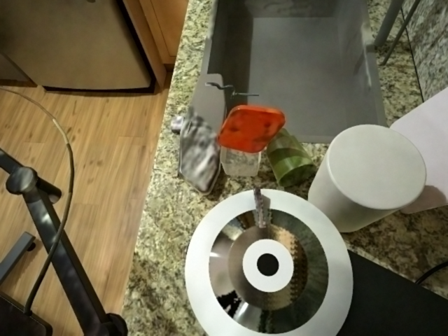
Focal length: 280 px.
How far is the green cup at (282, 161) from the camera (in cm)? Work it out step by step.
True size ≈ 7.2 cm
Edges: (272, 169), (302, 147)
Apparent size = √((302 − 272)² + (169 − 147)²) = 37 px
Depth = focal length × true size / apparent size = 280 × 7.2 / 37 = 54.5 cm
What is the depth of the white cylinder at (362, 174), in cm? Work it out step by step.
True size ≈ 12.3 cm
Edges: (330, 143), (398, 209)
Apparent size = √((398 − 330)² + (209 − 143)²) = 95 px
Depth = focal length × true size / apparent size = 280 × 12.3 / 95 = 36.3 cm
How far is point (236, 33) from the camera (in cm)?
100.3
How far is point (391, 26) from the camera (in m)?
0.66
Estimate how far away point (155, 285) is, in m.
0.52
